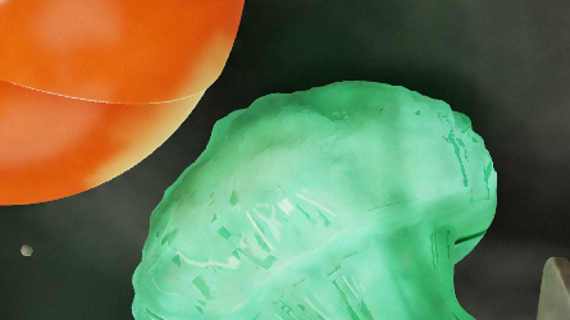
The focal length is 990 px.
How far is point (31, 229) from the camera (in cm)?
17.0
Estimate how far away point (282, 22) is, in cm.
15.3
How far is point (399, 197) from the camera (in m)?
0.128
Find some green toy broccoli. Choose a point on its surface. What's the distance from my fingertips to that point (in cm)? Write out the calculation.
Where the fingertips would meet: at (265, 282), depth ~ 12.9 cm
Green toy broccoli: at (287, 245), depth ~ 12.6 cm
Forward = object depth - fingertip depth = 12.6 - 12.9 = -0.3 cm
Right of the fingertips ~ 0.3 cm
Down from the fingertips ~ -0.5 cm
Distance = sqrt(forward**2 + right**2 + down**2) = sqrt((-0.3)**2 + 0.3**2 + (-0.5)**2) = 0.7 cm
